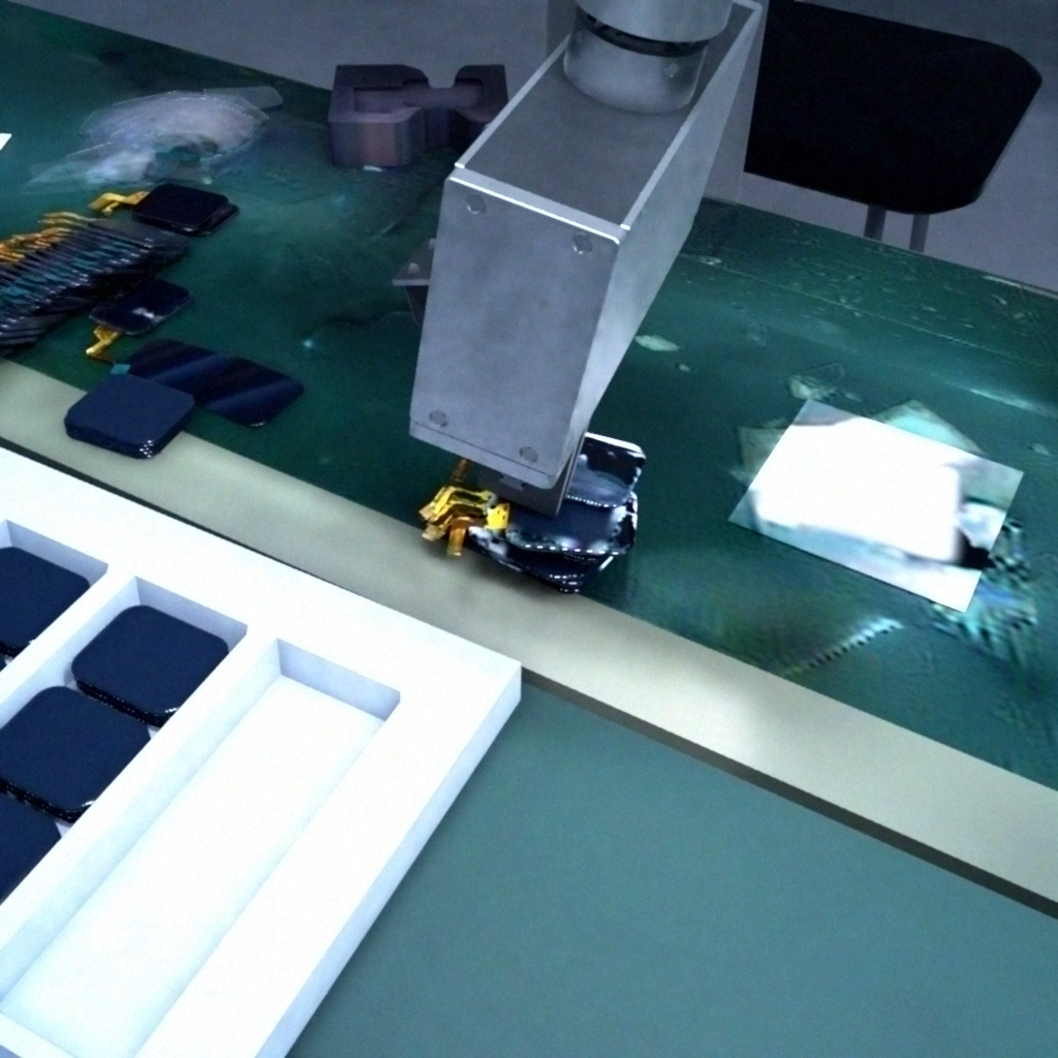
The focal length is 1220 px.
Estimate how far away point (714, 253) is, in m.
0.638
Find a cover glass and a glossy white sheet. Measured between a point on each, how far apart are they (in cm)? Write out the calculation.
Cover glass: at (119, 394), depth ≈ 53.0 cm
Glossy white sheet: at (916, 486), depth ≈ 50.8 cm
Difference across the image ≈ 34.1 cm
Depth difference = 53.0 - 50.8 = 2.2 cm
Total distance = sqrt(difference across the image^2 + depth difference^2) = sqrt(34.1^2 + 2.2^2) = 34.2 cm
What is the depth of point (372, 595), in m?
0.459
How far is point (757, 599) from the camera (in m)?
0.462
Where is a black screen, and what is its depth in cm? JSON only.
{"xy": [188, 211], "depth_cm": 64.5}
